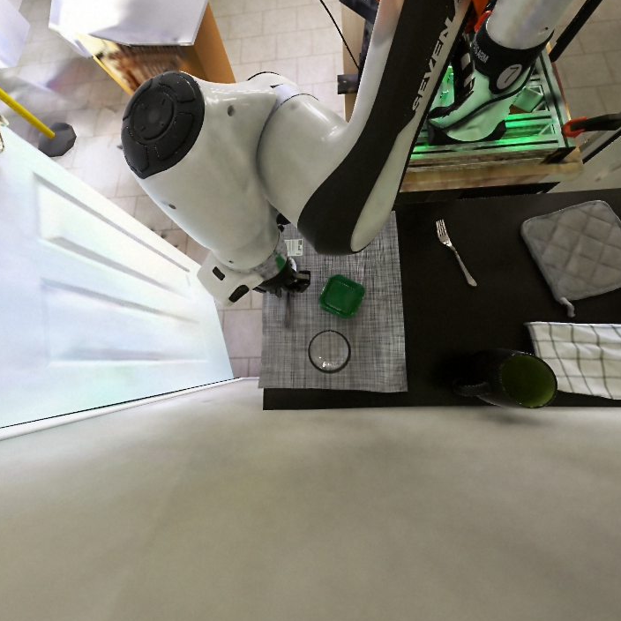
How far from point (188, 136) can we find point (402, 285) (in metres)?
0.454

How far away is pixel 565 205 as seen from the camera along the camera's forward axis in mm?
473

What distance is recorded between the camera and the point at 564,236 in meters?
0.444

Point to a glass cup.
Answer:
(332,347)

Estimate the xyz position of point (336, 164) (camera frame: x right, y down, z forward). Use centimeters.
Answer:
(1.9, -10.3, 14.7)

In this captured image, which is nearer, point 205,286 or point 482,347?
point 205,286

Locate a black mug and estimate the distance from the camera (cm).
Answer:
[535,377], 32.9 cm

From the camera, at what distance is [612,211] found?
44.9 centimetres

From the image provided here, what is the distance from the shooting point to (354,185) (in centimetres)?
14.4

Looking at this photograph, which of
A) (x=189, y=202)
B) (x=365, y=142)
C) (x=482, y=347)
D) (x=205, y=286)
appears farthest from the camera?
(x=482, y=347)

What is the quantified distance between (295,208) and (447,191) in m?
0.647

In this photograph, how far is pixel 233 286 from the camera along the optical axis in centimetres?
26.5

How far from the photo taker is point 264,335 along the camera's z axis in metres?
0.477

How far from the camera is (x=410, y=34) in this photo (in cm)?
10.4

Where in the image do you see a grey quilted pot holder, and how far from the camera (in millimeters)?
[577, 247], 436 millimeters

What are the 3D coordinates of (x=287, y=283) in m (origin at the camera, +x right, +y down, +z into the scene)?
(-0.043, -0.048, 0.385)

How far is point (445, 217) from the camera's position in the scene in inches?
19.70

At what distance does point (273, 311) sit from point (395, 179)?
380mm

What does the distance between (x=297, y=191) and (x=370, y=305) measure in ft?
1.133

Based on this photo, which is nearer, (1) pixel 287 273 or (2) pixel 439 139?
(1) pixel 287 273
